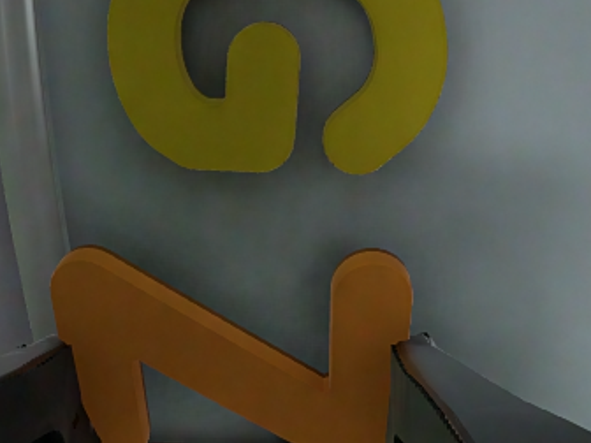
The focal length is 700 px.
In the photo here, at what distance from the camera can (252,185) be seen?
98 mm

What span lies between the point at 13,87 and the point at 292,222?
0.146 ft

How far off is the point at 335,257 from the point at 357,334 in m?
0.023

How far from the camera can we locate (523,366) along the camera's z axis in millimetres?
107

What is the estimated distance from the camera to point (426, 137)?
95 mm

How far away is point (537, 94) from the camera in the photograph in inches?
3.61

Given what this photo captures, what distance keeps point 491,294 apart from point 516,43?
0.038 meters

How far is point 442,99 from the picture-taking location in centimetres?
9.3

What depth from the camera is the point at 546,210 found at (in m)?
0.098

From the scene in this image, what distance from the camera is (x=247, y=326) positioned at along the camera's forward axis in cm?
10.6

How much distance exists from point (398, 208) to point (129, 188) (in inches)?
1.51

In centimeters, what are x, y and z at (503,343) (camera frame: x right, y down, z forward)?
(3.3, 1.9, 10.6)

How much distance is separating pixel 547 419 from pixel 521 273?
55 mm

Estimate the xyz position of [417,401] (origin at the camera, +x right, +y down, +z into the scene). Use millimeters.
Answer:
(11, 16, 62)

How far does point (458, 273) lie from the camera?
0.102m

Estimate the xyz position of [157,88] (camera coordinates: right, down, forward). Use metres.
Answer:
(-0.018, -0.017, 0.089)

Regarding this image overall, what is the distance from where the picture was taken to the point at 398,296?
78mm
